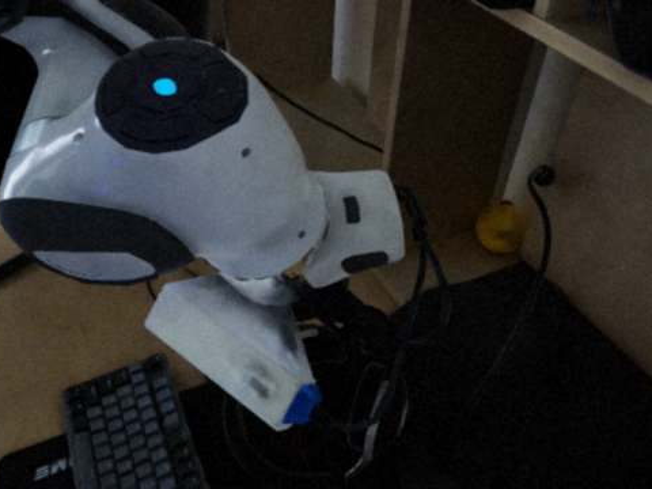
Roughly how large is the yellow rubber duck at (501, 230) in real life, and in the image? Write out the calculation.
Real size ≈ 7.8 cm
Edge pixels: (489, 211), (514, 249)
Apparent size = sqrt((514 - 489)^2 + (249 - 211)^2) = 45 px
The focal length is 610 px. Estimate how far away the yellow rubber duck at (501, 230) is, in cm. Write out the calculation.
Depth = focal length * real size / apparent size = 610 * 7.8 / 45 = 105.7 cm
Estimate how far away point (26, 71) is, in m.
0.812
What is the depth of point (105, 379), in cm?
76.9
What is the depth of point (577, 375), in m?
0.837
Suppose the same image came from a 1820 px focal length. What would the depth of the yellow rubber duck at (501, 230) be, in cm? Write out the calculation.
Depth = focal length * real size / apparent size = 1820 * 7.8 / 45 = 315.5 cm
